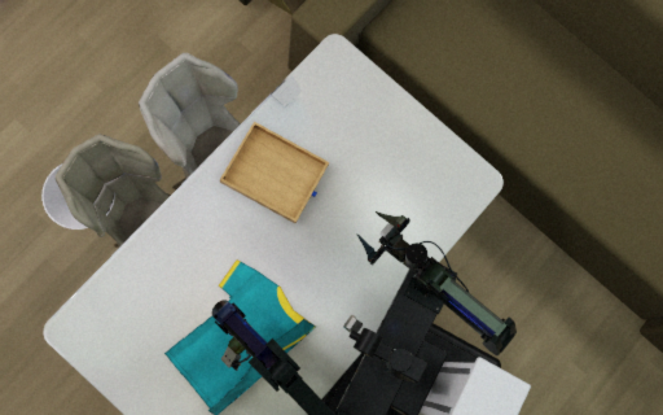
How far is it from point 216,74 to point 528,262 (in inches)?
64.68

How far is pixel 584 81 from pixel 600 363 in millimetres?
1206

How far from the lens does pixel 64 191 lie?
88.93 inches

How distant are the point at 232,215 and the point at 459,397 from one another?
0.974m

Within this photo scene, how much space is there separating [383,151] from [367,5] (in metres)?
0.653

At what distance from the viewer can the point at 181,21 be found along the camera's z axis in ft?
11.011

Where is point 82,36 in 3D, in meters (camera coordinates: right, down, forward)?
(-1.101, -0.752, 3.301)

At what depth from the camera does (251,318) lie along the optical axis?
93.83 inches

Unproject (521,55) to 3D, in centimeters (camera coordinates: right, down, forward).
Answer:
(76.6, -61.5, 302.1)

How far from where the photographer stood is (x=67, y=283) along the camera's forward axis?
3.090 meters

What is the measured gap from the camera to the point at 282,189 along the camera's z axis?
2474 mm

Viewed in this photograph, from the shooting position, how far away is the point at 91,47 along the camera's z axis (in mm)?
3296

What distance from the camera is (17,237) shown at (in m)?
3.108

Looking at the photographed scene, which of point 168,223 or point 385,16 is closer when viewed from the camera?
point 168,223

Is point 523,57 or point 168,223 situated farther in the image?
point 523,57

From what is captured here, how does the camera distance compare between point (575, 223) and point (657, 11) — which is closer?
point (657, 11)

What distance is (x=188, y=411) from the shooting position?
7.599ft
